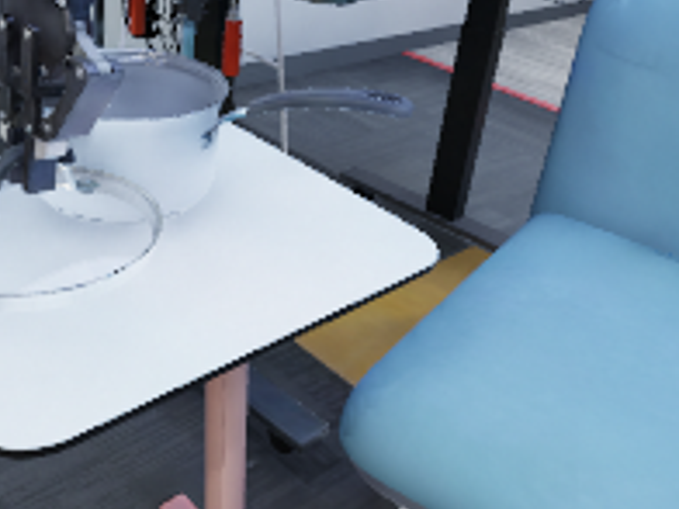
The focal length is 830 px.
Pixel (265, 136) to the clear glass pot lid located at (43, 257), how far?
77.6 inches
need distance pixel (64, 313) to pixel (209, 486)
7.8 inches
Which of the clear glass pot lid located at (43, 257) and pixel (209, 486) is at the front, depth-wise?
the clear glass pot lid located at (43, 257)
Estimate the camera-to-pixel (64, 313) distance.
21.9 inches
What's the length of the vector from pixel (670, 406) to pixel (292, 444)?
23.6 inches
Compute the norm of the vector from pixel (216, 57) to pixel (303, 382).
24.7 inches
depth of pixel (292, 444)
49.8 inches
